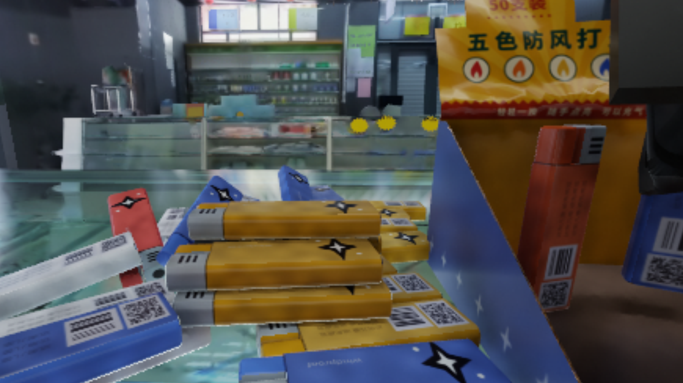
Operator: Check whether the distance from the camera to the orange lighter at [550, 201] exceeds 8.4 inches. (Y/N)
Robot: N.
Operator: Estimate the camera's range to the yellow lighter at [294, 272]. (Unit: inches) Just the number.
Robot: 5.1
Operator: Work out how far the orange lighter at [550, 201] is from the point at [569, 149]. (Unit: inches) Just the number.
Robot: 0.8
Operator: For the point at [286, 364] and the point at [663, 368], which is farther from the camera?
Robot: point at [663, 368]
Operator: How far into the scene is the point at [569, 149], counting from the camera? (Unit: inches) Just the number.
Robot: 6.1
